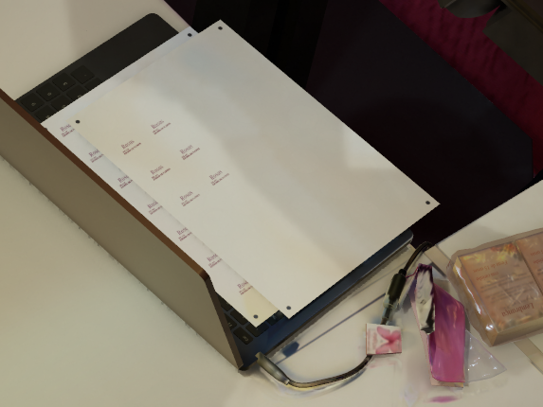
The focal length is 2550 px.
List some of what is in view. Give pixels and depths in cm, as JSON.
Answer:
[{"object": "purple plastic bag", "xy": [445, 345], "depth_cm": 231.4}, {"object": "power cable", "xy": [273, 369], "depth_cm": 227.6}, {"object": "white label sheet", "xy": [328, 195], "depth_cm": 240.6}, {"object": "laptop", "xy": [143, 248], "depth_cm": 216.6}]

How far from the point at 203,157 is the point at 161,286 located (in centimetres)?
20.6

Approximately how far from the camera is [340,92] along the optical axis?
326.5 cm

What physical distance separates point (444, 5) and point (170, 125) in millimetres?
323

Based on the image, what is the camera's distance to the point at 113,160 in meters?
2.391

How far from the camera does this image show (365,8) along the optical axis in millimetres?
3362

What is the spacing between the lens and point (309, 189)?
2406mm

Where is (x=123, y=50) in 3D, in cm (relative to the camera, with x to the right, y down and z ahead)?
(-14.4, -14.9, 248.3)

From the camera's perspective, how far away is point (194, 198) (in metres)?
2.378

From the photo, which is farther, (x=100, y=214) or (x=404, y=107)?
(x=404, y=107)

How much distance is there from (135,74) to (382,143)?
31.79 inches

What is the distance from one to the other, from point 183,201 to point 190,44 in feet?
0.642

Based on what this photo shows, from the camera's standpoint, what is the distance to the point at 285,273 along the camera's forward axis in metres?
2.341

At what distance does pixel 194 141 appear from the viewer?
95.31 inches

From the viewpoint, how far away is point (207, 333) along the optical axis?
7.382 ft

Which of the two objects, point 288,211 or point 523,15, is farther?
point 288,211

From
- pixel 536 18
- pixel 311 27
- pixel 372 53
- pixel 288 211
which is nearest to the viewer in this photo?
pixel 536 18

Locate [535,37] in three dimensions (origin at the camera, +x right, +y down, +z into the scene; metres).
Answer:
(0.230, -0.145, 2.216)
